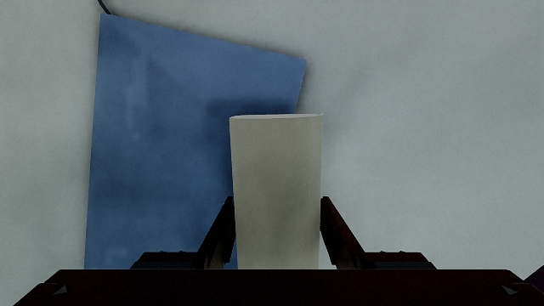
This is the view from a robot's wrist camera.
sideways offset of the surface at (127, 43) from fingertips: left 106mm
lateral correction for the surface at (146, 81): left
gripper-frame vertical shift to the surface at (127, 43): up 113mm
the surface at (513, 76) lateral side vs the fingertips: right
the surface at (146, 81) axial distance ahead of gripper: 30mm
the surface at (513, 76) offset above or below gripper aim (wrist camera): up 91mm
Vertical end effector aim correction toward the surface at (146, 81) (wrist cam): up
